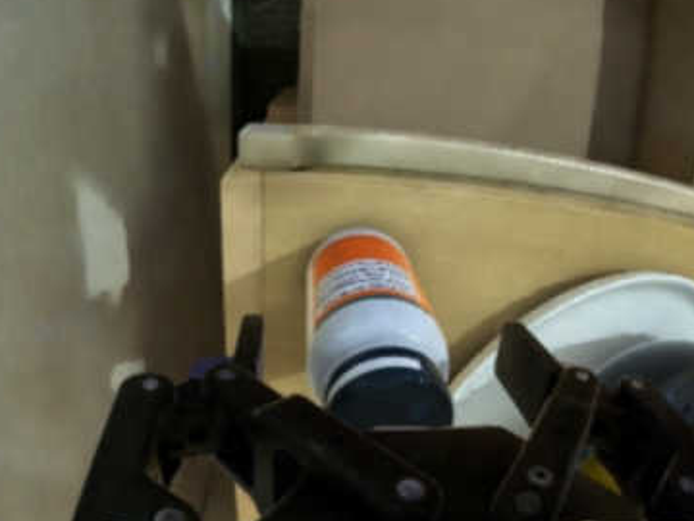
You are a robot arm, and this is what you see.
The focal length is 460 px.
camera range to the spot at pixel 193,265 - 54.2 centimetres
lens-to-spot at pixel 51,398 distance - 20.2 centimetres
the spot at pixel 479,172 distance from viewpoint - 24.4 centimetres
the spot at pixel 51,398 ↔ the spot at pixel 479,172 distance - 26.2 centimetres
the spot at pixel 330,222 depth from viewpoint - 21.4 centimetres
